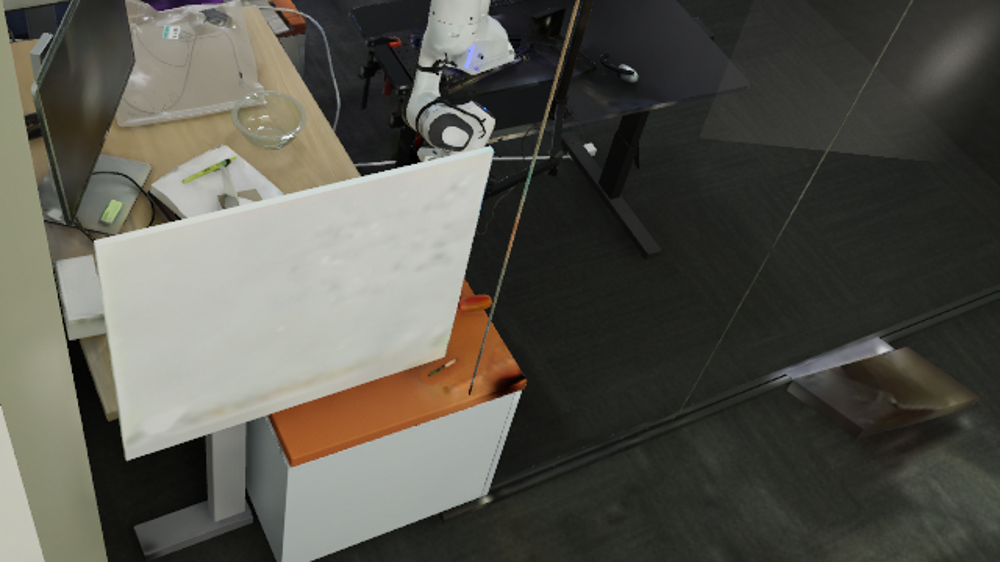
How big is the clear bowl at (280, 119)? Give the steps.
Physical size ≈ 17.6 cm
Edge pixels: (231, 120), (305, 120)
Size in the image = 305 - 231 = 74 px
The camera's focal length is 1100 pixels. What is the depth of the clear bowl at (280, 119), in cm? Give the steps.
Distance = focal length * physical size / size in the image = 1100 * 17.6 / 74 = 261.6 cm
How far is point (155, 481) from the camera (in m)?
2.837
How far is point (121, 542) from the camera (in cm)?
271.4
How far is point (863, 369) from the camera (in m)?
3.452
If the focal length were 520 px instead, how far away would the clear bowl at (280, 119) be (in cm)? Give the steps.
Distance = focal length * physical size / size in the image = 520 * 17.6 / 74 = 123.7 cm
